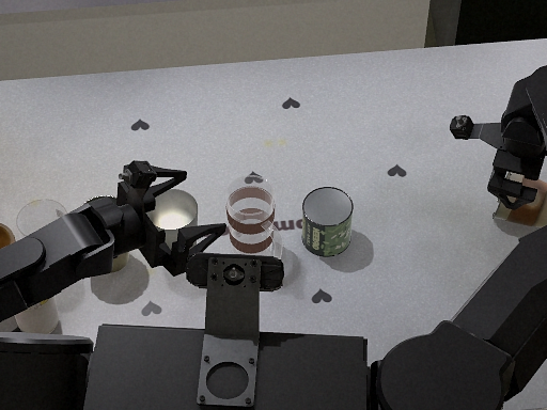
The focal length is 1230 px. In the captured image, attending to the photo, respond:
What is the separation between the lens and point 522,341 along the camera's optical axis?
1206 mm

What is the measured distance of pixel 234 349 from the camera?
1.164 meters

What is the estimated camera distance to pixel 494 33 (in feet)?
9.378

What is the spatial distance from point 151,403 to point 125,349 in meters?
0.064

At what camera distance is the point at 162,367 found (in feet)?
3.793

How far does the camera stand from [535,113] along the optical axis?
5.140 ft

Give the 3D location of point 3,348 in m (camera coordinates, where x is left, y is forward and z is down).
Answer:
(0.253, 1.153, 0.135)

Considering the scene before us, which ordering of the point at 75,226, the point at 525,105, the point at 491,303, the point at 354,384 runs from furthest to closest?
1. the point at 525,105
2. the point at 75,226
3. the point at 491,303
4. the point at 354,384

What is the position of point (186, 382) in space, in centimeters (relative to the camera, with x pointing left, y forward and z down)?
(8.1, 114.6, 16.6)

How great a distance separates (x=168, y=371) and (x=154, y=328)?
50mm

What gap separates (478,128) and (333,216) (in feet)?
0.790

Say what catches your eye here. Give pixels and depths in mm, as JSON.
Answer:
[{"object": "clear mug", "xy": [241, 204], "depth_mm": 1797}, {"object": "green tin can", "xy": [319, 233], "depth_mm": 1781}]

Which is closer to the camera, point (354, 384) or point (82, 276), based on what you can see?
point (354, 384)

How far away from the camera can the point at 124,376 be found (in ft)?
3.776

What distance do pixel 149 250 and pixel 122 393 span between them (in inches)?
15.76

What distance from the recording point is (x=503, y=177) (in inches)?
67.76

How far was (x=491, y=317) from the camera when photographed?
4.001 ft

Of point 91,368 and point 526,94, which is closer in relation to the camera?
point 91,368
